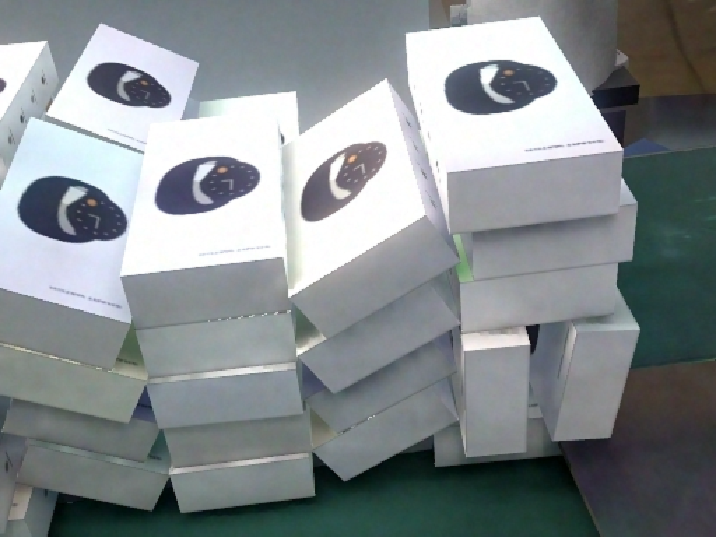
Distance of the spot at <235, 220> relative to the spot at <476, 428>, in mm? Use a full sentence. The estimated distance from the spot at <235, 220> to the spot at <476, 428> is 170 mm.
What distance separates the spot at <211, 302> from the camera, in mm? Use a full sentence. Along the camera's viewing axis, the spot at <211, 302> is 455 mm out.
How far does the camera sit from the spot at <476, 428>, in mm? Use a full sentence. In camera coordinates, the spot at <476, 428> has a depth of 496 mm.
closest to cam between the spot at <90, 52> and the spot at <112, 386>? Use a full sentence. Of the two, the spot at <90, 52> and the spot at <112, 386>, the one nearest the camera is the spot at <112, 386>.
Say how far the spot at <211, 302> is from the spot at <112, 386>. Report lengths in mm. Use a full sentence. The Euclidean distance from the spot at <211, 302> to the spot at <112, 386> measures 73 mm.
Along the viewing direction, how far away is the spot at <274, 225>, in mm? Use a full sentence. The spot at <274, 225> has a depth from the camera of 465 mm.
